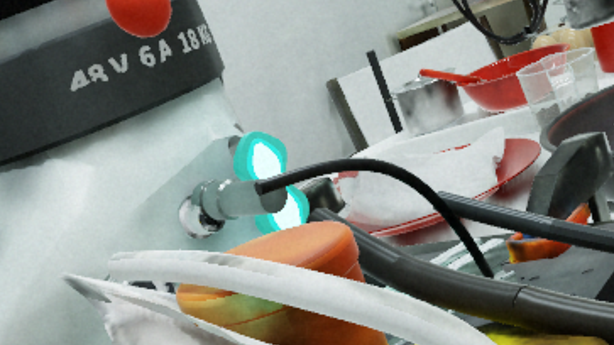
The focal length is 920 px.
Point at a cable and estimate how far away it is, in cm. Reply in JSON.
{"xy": [564, 230], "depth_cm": 26.4}
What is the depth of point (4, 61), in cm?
33.9
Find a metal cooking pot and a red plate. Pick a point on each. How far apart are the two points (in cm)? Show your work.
Metal cooking pot: at (440, 107), depth ≈ 132.3 cm
Red plate: at (511, 161), depth ≈ 94.0 cm
Offset across the image ≈ 14.1 cm
Depth offset = 132.3 - 94.0 = 38.3 cm
Total distance = √(offset across the image² + depth offset²) = √(14.1² + 38.3²) = 40.8 cm
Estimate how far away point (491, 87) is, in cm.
123.0
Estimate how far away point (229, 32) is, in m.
1.993
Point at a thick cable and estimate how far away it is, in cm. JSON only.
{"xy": [493, 306], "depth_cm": 21.0}
